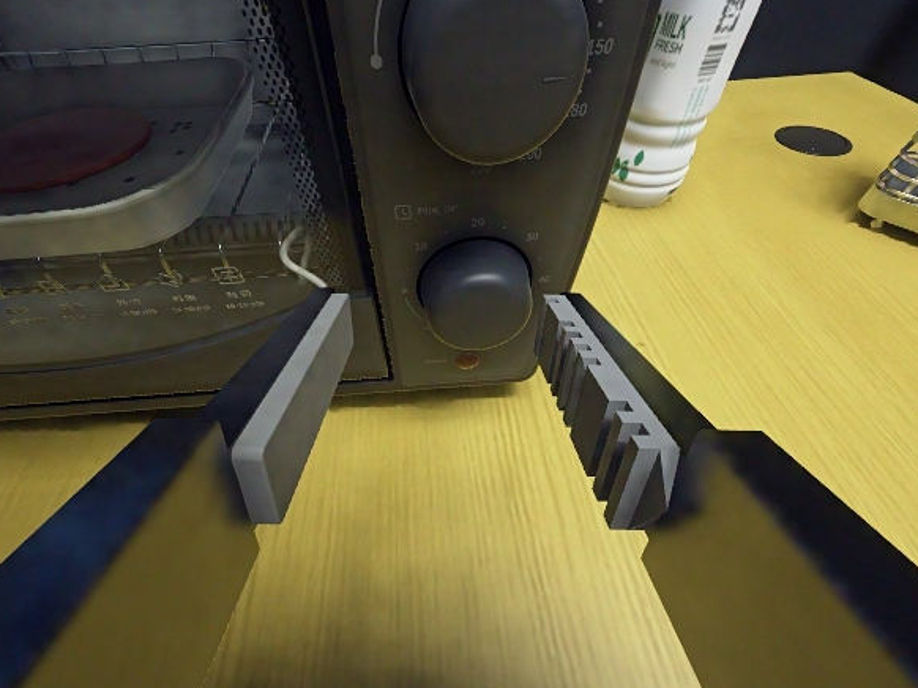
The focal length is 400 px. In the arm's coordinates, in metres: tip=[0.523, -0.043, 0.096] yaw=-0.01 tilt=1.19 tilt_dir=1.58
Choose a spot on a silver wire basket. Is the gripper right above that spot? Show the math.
Silver wire basket: at (906, 207)
Where the gripper would land: (448, 511)
Offset right in the image: about 0.292 m
Offset up in the image: about 0.189 m
Image right, in the arm's axes = (cos(yaw), sin(yaw)) = (cos(-0.01), sin(-0.01)) = (1.000, -0.010)
Image up, in the arm's axes = (-sin(yaw), cos(yaw)) = (0.010, 1.000)
Move = offset right * image right + offset up * image up = 0.292 * (1.000, -0.010) + 0.189 * (0.010, 1.000) = (0.294, 0.186) m
New position = tip + move = (0.523, -0.043) + (0.294, 0.186) = (0.817, 0.143) m
Distance to move = sqrt(0.294^2 + 0.186^2) = 0.348 m
Lined up (within 0.02 m)? 0.348 >= 0.02, so no
